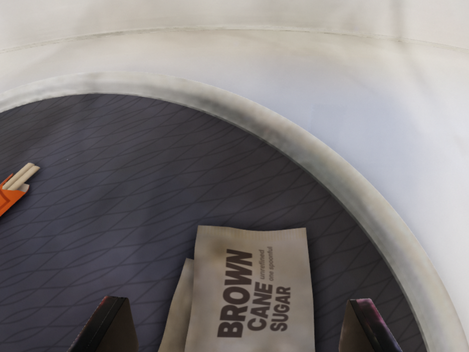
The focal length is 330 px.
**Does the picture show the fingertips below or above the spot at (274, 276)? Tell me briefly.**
In the picture, the fingertips are below the spot at (274, 276).

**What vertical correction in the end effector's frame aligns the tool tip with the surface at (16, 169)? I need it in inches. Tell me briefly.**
Move the gripper 1.1 inches up.

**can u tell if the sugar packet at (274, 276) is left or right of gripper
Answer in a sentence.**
With respect to the fingers, the sugar packet at (274, 276) is located on the right.

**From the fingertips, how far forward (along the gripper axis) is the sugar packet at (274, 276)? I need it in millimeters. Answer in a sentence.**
Looking down the gripper's axis, the fingertips are behind the sugar packet at (274, 276) by 33 millimeters.

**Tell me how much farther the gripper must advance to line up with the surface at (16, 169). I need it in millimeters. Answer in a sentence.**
The axial distance from the jaws to the surface at (16, 169) is 89 millimeters.

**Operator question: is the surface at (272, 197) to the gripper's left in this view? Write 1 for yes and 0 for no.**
0

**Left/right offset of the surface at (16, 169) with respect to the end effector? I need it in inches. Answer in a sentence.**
The side-to-side move that centers the gripper on the surface at (16, 169) is 5.8 inches left.

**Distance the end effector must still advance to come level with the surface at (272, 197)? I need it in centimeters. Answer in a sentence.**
For the fingertips to be even with the surface at (272, 197), the arm must advance 7.4 centimeters.

